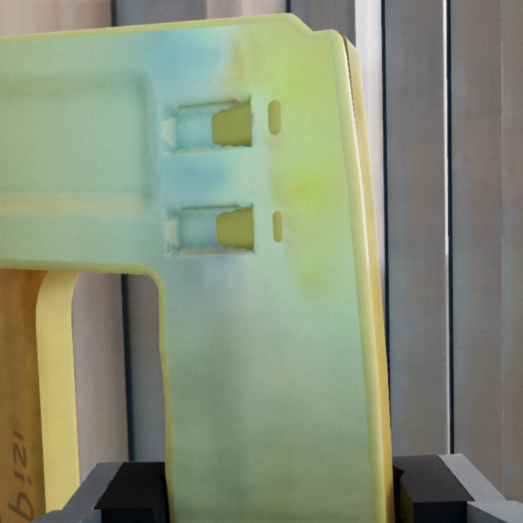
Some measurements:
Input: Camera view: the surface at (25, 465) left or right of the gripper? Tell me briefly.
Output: Left.
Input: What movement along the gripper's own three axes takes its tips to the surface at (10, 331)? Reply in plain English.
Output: 0.095 meters to the left, 0.017 meters up and 0.068 meters forward to reach the surface at (10, 331).
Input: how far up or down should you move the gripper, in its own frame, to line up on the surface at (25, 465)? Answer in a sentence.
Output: For the arm to point straight at the surface at (25, 465), its up/down shift in gripper coordinates is 0.031 meters down.
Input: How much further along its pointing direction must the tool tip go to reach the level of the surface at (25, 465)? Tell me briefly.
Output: 0.065 meters in the pointing direction.
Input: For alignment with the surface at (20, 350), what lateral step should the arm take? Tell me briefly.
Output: Around 0.090 meters to the left.
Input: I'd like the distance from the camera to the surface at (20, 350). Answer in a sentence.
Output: I'd estimate 0.150 meters.
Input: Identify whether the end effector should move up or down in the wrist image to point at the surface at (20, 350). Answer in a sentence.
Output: The gripper should go up.
